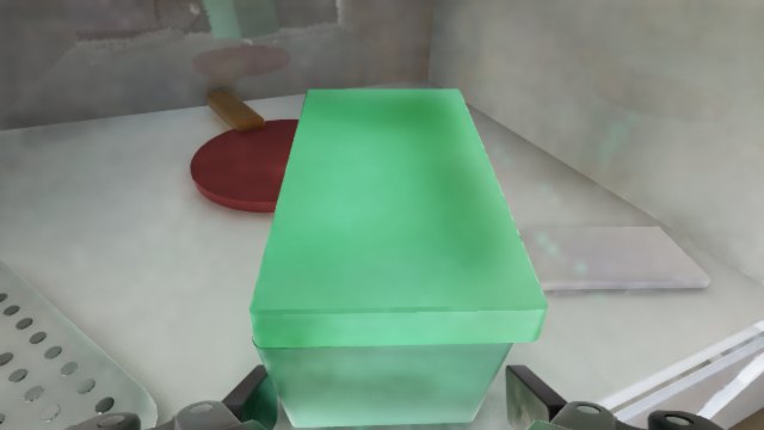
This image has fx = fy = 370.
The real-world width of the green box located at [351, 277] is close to eight centimetres.
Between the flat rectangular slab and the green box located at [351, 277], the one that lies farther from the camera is the flat rectangular slab.
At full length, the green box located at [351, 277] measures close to fifteen centimetres.
